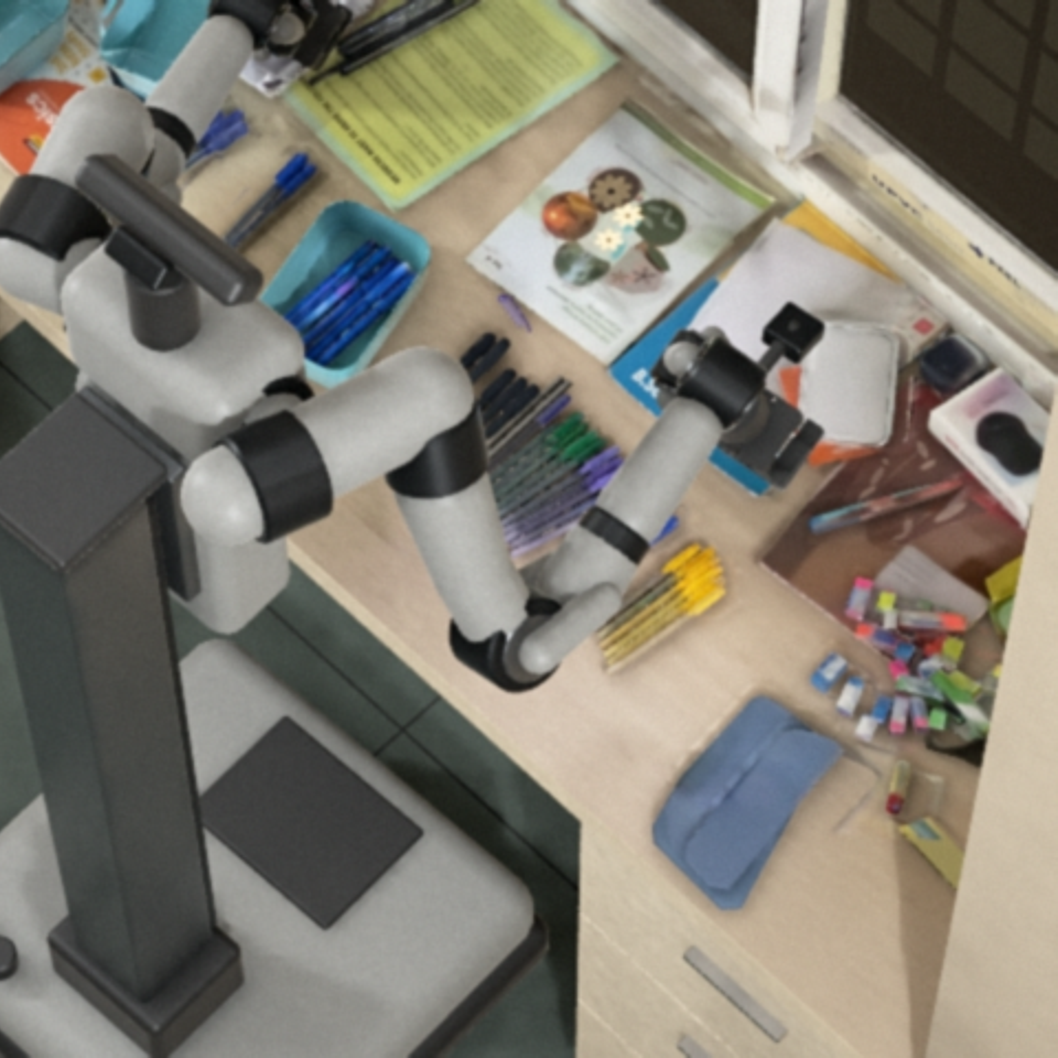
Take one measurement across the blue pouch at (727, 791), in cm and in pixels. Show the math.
True size ≈ 10.3 cm
Endpoints: (690, 767), (784, 828)
Size in the image = √((784 - 690)² + (828 - 767)²) = 112 px
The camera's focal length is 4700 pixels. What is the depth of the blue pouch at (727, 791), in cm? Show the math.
Depth = focal length · true size / size in the image = 4700 · 10.3 / 112 = 432.2 cm
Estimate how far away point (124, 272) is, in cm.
374.6
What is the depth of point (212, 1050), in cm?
473.6
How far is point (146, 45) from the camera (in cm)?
465.4
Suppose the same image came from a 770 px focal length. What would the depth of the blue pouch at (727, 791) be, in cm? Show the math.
Depth = focal length · true size / size in the image = 770 · 10.3 / 112 = 70.8 cm
